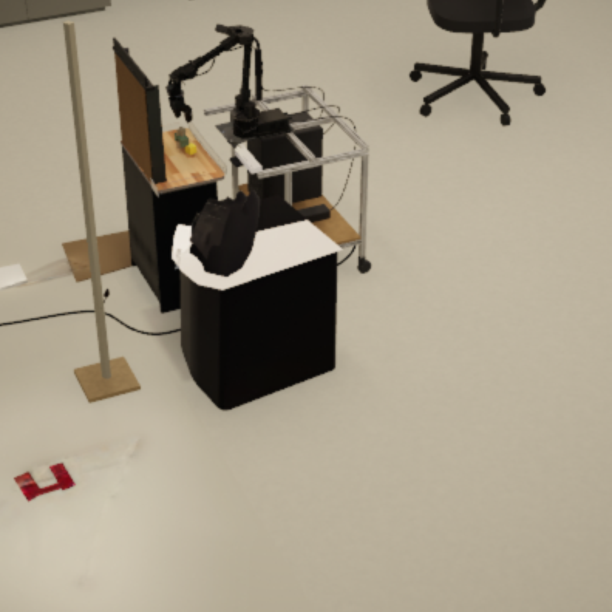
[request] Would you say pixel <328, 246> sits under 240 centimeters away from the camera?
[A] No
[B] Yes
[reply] [A]
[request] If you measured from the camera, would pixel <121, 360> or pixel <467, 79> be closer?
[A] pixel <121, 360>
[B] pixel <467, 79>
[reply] [A]
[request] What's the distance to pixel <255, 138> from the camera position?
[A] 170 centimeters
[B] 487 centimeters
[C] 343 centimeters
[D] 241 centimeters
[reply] [B]
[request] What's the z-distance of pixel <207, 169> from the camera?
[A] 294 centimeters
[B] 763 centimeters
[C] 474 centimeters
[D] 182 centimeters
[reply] [C]
